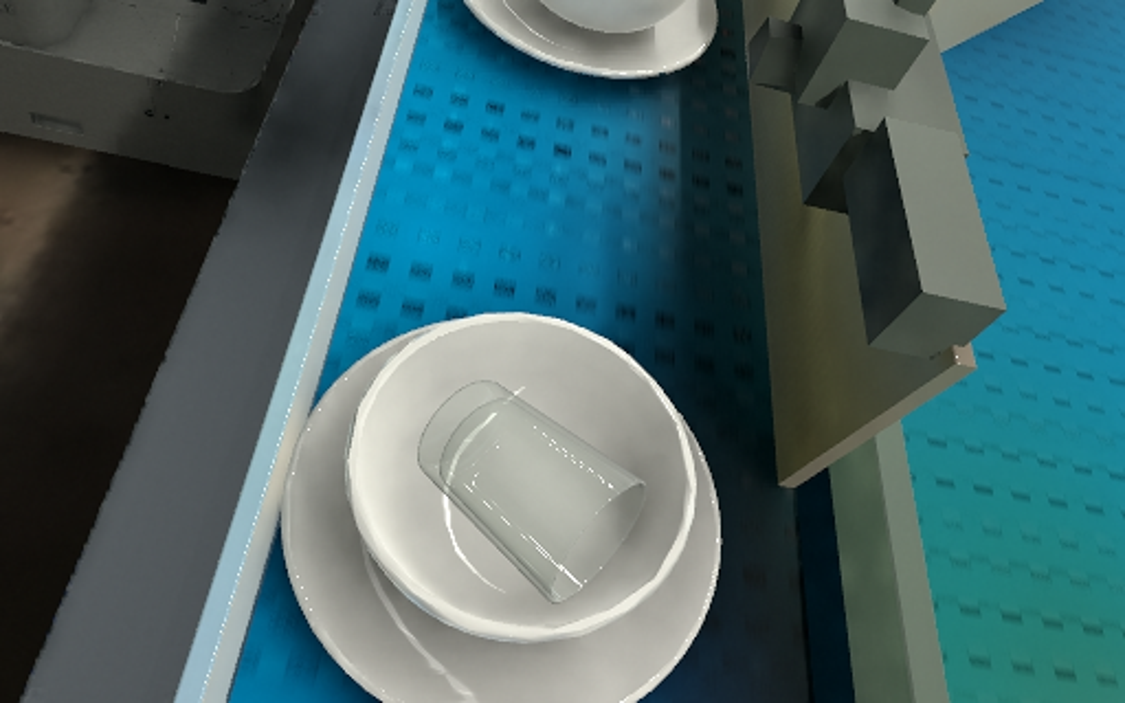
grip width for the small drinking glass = 0.04 meters
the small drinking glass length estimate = 0.08 meters
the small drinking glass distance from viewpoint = 0.25 meters
